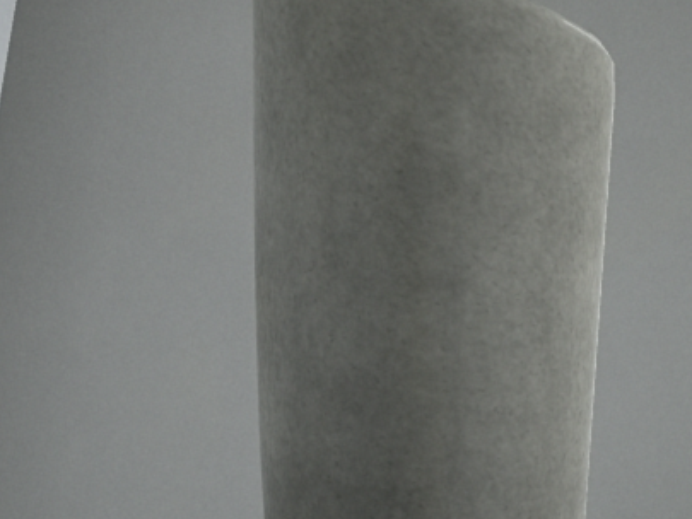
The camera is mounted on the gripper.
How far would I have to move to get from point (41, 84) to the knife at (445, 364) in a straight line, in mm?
381

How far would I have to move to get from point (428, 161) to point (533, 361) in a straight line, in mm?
21

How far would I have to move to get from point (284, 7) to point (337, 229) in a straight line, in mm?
22

